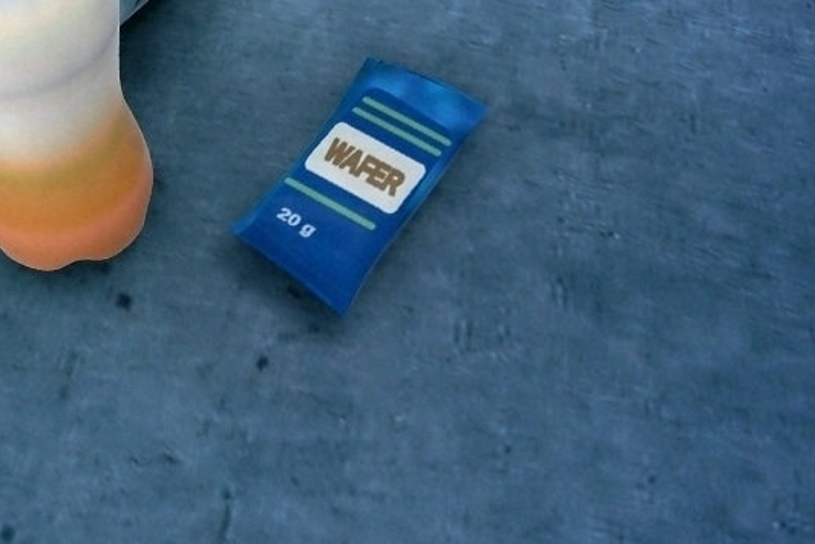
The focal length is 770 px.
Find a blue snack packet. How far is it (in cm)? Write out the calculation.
Position in the image: (328, 203)
Endpoints: (312, 139), (414, 211)
Span in the image = √((414 - 312)² + (211 - 139)²) = 125 px
Real span ≈ 5.5 cm
Distance = focal length · real span / span in the image = 770 · 5.5 / 125 = 33.9 cm
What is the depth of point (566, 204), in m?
0.372
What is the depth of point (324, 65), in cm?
39.1
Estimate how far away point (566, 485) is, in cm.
30.9
